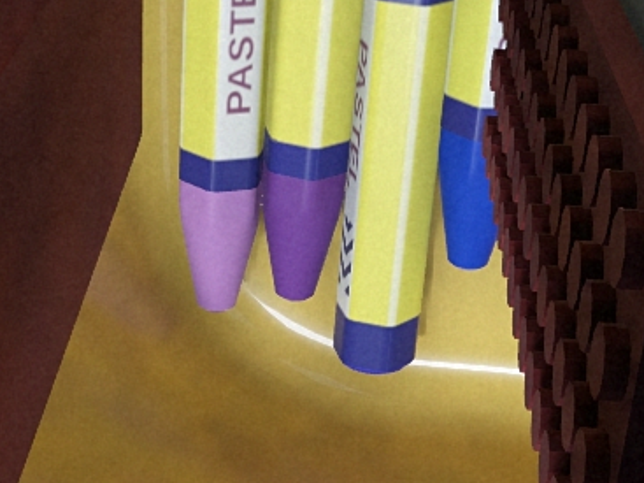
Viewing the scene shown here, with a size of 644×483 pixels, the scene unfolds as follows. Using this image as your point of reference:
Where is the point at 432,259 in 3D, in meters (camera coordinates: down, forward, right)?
(0.002, 0.205, 0.015)

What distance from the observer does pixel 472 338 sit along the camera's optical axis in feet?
0.688

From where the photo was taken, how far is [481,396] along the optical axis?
0.693 ft

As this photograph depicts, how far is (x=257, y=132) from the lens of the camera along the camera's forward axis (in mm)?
191

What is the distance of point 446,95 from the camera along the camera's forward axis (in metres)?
0.187

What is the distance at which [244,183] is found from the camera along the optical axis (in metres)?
0.193

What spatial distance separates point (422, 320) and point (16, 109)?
14.6cm

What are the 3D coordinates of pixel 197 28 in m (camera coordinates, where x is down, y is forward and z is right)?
(-0.026, 0.185, -0.015)

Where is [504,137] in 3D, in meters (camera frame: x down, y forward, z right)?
(-0.007, 0.098, 0.012)

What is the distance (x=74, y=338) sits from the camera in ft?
0.594

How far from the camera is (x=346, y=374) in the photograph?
213 millimetres

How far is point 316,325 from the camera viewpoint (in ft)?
0.694

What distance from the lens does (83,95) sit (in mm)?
86
